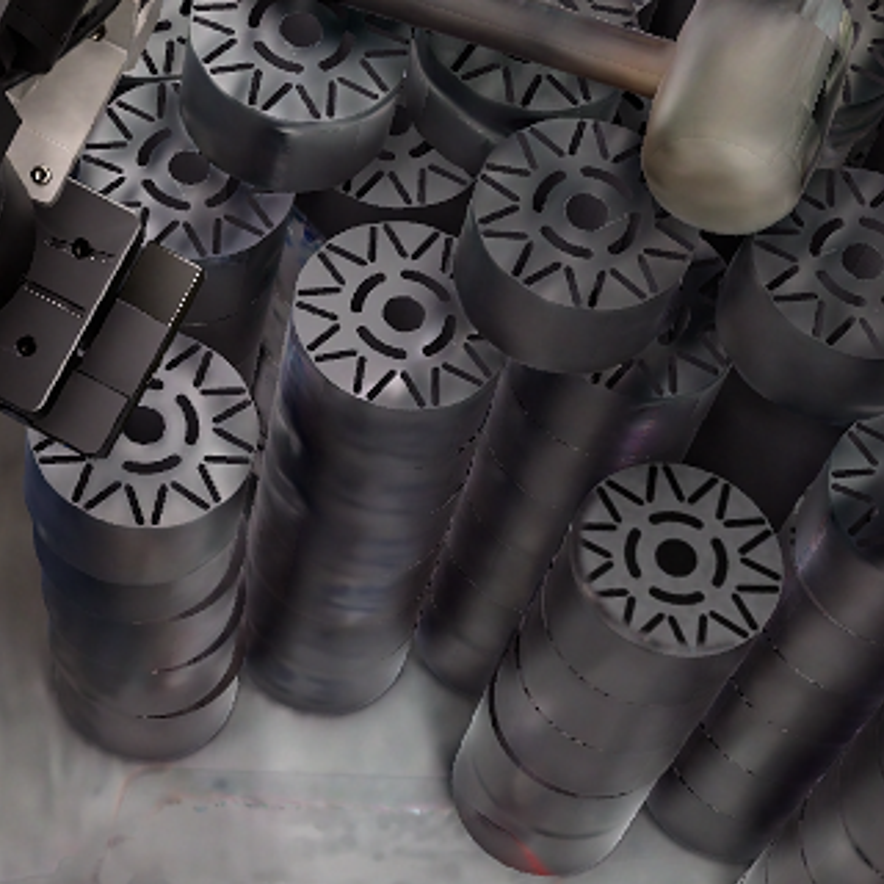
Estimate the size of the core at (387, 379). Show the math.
Real span: about 8.5 cm
Edges: (368, 468), (423, 224)
Apparent span = sqrt((423 - 368)^2 + (468 - 224)^2) = 250 px
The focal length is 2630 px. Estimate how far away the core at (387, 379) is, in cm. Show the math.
Depth = focal length * real span / apparent span = 2630 * 8.5 / 250 = 89.4 cm
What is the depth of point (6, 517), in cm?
110.2
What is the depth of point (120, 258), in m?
0.73
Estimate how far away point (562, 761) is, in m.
0.97
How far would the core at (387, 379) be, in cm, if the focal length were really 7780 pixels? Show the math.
Depth = focal length * real span / apparent span = 7780 * 8.5 / 250 = 264.5 cm
